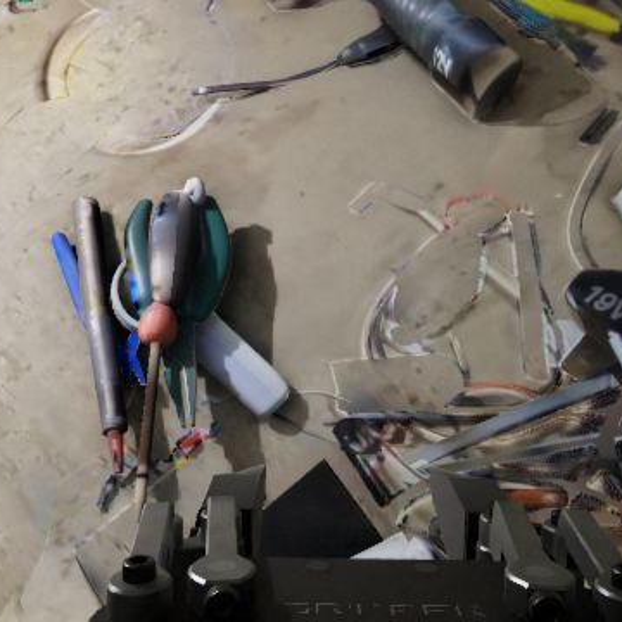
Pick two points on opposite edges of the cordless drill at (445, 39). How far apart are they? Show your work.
Real size ≈ 4.2 cm
Opposite edges: (425, 61), (468, 17)
Size in pixels = √((468 - 425)² + (61 - 17)²) = 62 px
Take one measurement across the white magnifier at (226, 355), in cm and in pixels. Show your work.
Real size ≈ 7.3 cm
Opposite edges: (195, 326), (279, 406)
Size in pixels = √((279 - 195)² + (406 - 326)²) = 116 px
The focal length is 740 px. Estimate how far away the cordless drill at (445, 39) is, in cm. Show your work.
Distance = focal length · real size / size in pixels = 740 · 4.2 / 62 = 50.1 cm
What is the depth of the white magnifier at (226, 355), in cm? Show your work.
Distance = focal length · real size / size in pixels = 740 · 7.3 / 116 = 46.6 cm
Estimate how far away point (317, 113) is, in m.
0.544
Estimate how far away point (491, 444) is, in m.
0.465
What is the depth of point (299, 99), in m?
0.548
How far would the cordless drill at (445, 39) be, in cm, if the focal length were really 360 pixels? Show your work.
Distance = focal length · real size / size in pixels = 360 · 4.2 / 62 = 24.4 cm
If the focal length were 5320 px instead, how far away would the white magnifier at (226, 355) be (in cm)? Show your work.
Distance = focal length · real size / size in pixels = 5320 · 7.3 / 116 = 334.8 cm
